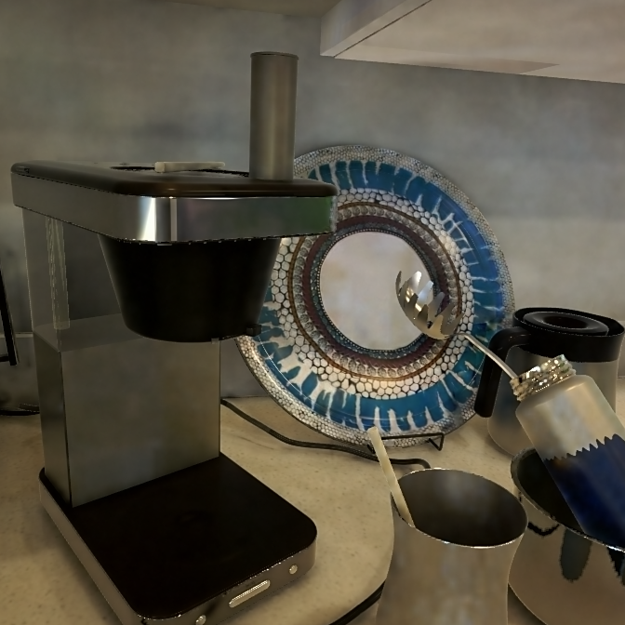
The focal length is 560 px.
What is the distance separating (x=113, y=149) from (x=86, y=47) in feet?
0.408

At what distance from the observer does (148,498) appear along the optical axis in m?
0.535

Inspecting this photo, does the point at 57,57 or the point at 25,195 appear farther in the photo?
the point at 57,57

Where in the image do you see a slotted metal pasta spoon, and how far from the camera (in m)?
(407, 294), 0.624 m

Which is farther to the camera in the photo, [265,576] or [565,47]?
[565,47]

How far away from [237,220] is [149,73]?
0.484 m

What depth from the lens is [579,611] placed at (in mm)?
422

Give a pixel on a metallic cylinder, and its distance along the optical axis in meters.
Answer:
(273, 117), 0.374 meters

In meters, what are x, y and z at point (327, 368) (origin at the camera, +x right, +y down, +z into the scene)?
(0.020, 0.074, 0.742)

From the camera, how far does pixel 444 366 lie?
79.3cm

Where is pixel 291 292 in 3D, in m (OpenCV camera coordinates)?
(-0.028, -0.027, 0.753)

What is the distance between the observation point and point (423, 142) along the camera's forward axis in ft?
2.798

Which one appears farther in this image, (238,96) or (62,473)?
(238,96)

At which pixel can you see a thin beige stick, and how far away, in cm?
(387, 469), 33.3 cm

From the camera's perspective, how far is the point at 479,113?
862mm

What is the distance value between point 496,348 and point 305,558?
35.0cm

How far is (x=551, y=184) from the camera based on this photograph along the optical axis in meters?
0.925

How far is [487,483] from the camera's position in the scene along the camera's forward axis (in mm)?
372

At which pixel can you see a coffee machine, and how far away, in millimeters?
(157,524), 498 millimeters

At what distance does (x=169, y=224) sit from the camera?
0.329m

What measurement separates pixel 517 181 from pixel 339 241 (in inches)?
13.04
